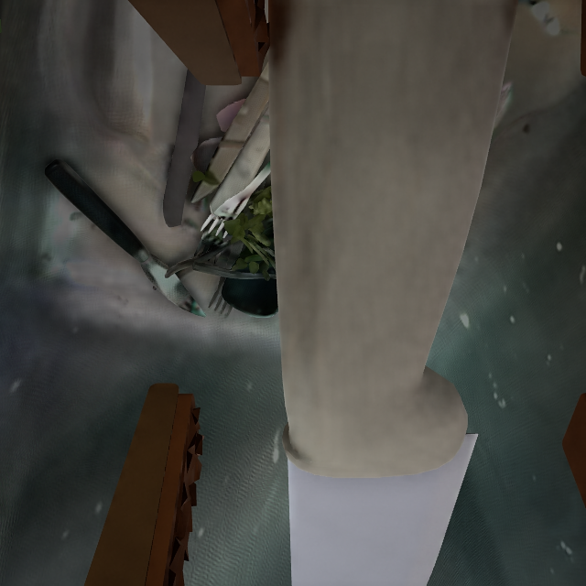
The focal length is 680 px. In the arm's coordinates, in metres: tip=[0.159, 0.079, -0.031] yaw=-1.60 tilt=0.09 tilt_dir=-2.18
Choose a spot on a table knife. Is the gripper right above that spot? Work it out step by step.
Table knife: pixel (230, 183)
Going straight down, the gripper lands at: (383, 400)
Gap right in the picture ~ -0.033 m
Gap up in the picture ~ -0.192 m (measured parallel to the ground, though from here the point appears above the landing spot)
Picture right, in the arm's axes = (cos(yaw), sin(yaw)) = (cos(-1.60), sin(-1.60)) = (-0.029, -1.000)
Picture up, in the arm's axes = (-sin(yaw), cos(yaw)) = (1.000, -0.029)
Move = gap right * picture right + gap up * picture up = -0.033 * (-0.029, -1.000) + (-0.192) * (1.000, -0.029) = (-0.191, 0.039) m
Target = tip + move = (0.159, 0.079) + (-0.191, 0.039) = (-0.032, 0.118) m
Length of the move = sqrt((-0.191)**2 + 0.039**2) = 0.195 m
Lined up (within 0.02 m)? 0.195 >= 0.02, so no
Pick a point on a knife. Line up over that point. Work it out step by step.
Knife: pixel (89, 198)
Going straight down, the gripper lands at: (383, 400)
Gap right in the picture ~ -0.136 m
Gap up in the picture ~ -0.198 m (measured parallel to the ground, though from here the point appears above the landing spot)
Picture right, in the arm's axes = (cos(yaw), sin(yaw)) = (cos(-1.60), sin(-1.60)) = (-0.029, -1.000)
Picture up, in the arm's axes = (-sin(yaw), cos(yaw)) = (1.000, -0.029)
Move = gap right * picture right + gap up * picture up = -0.136 * (-0.029, -1.000) + (-0.198) * (1.000, -0.029) = (-0.194, 0.142) m
Target = tip + move = (0.159, 0.079) + (-0.194, 0.142) = (-0.035, 0.221) m
Length of the move = sqrt((-0.194)**2 + 0.142**2) = 0.240 m
Already lined up (within 0.02 m)? 0.240 >= 0.02, so no
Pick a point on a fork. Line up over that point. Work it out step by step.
Fork: pixel (229, 212)
Going straight down, the gripper lands at: (383, 400)
Gap right in the picture ~ -0.036 m
Gap up in the picture ~ -0.215 m (measured parallel to the ground, though from here the point appears above the landing spot)
Picture right, in the arm's axes = (cos(yaw), sin(yaw)) = (cos(-1.60), sin(-1.60)) = (-0.029, -1.000)
Picture up, in the arm's axes = (-sin(yaw), cos(yaw)) = (1.000, -0.029)
Move = gap right * picture right + gap up * picture up = -0.036 * (-0.029, -1.000) + (-0.215) * (1.000, -0.029) = (-0.214, 0.042) m
Target = tip + move = (0.159, 0.079) + (-0.214, 0.042) = (-0.055, 0.121) m
Length of the move = sqrt((-0.214)**2 + 0.042**2) = 0.218 m
Already lined up (within 0.02 m)? 0.218 >= 0.02, so no
